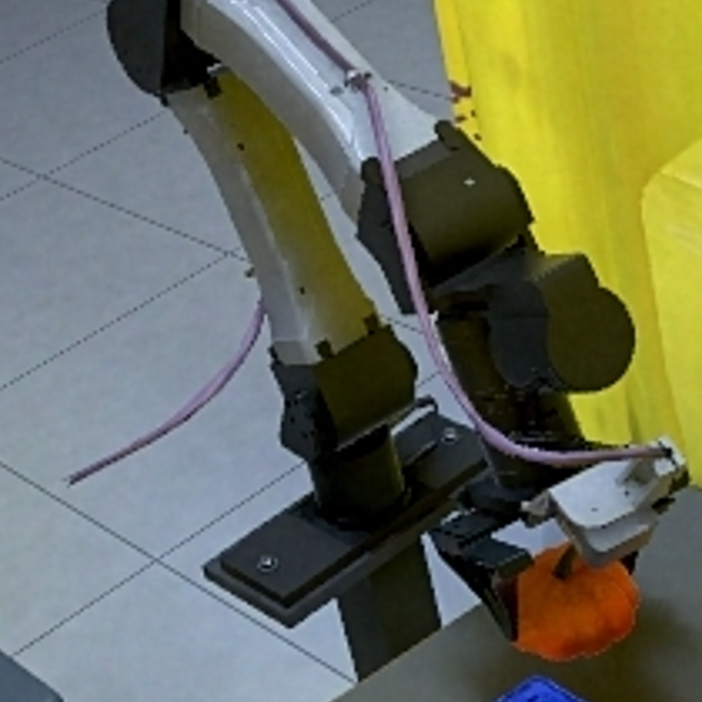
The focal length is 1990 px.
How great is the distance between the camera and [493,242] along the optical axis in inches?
44.09

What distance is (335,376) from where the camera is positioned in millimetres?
1298

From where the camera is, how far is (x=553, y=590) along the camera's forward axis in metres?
1.19

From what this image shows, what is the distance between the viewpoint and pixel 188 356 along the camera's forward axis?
3155 mm

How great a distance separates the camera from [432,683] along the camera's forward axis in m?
1.25

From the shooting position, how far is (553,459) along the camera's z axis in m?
1.02

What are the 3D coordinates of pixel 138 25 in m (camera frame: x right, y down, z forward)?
(-0.131, -0.200, 1.234)

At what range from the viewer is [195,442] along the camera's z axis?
9.631 ft

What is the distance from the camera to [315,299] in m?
1.29

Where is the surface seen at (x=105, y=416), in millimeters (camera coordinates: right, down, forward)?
(-378, 100, 3052)

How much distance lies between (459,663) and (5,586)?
1.56 m

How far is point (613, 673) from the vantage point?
1228 millimetres

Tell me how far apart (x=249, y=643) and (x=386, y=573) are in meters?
1.13

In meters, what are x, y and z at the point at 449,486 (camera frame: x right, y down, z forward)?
(0.070, 0.096, 1.407)

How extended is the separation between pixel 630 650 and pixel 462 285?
285 mm
